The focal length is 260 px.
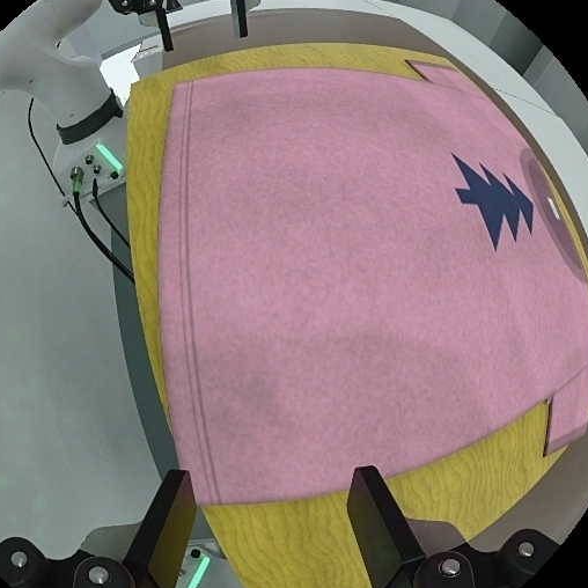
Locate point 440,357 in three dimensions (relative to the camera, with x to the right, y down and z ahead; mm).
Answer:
(82, 34, 127)

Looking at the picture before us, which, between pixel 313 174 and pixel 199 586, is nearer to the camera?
pixel 313 174

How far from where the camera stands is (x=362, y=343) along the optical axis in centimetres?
12.6

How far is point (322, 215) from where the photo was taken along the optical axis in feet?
0.464

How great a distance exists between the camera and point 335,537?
0.336 ft

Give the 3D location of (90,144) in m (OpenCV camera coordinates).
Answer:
(-0.336, -0.265, 0.299)

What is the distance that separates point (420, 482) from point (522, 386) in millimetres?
97

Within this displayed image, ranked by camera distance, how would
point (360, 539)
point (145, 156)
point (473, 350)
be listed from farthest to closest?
point (145, 156) > point (473, 350) > point (360, 539)

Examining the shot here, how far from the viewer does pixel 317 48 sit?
20.6 centimetres

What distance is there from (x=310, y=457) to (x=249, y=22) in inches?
33.11

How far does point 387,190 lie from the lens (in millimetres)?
150

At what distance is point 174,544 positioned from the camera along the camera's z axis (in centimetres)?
3.9

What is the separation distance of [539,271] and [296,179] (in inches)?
8.15

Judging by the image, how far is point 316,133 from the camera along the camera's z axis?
158 mm

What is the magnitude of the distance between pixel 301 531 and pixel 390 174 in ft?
0.730

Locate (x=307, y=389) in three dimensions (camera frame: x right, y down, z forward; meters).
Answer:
(0.007, 0.045, 0.119)

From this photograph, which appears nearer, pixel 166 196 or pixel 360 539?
pixel 360 539

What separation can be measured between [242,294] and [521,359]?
0.190 m

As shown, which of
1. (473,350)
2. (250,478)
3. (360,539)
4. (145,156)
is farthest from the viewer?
(145,156)

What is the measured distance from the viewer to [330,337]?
126mm

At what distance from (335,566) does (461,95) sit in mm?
441

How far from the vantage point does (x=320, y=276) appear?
0.435ft

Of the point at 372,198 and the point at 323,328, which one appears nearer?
the point at 323,328
